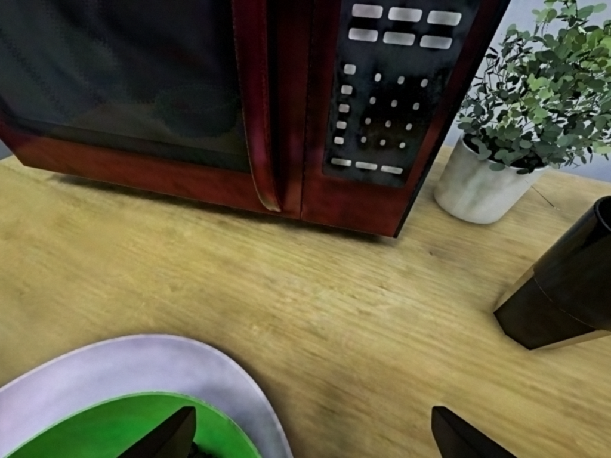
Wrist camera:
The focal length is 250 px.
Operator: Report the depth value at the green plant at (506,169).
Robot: 269mm.
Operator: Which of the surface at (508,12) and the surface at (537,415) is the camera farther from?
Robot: The surface at (508,12).
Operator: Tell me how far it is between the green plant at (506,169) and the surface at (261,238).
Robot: 285mm.
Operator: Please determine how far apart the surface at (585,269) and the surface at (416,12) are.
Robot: 192mm.
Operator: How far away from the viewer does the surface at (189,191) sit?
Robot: 291mm.
